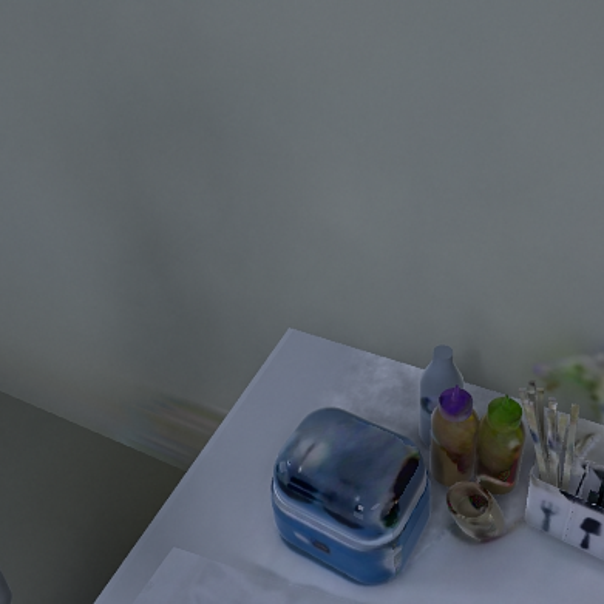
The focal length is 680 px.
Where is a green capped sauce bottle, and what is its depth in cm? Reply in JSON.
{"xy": [498, 470], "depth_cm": 95.6}
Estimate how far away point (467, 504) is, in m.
0.96
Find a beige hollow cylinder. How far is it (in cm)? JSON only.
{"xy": [475, 499], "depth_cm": 96.1}
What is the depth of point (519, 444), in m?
0.93
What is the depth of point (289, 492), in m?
0.90
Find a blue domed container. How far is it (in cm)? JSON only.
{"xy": [340, 476], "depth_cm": 87.5}
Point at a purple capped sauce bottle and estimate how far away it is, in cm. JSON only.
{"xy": [453, 451], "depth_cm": 95.4}
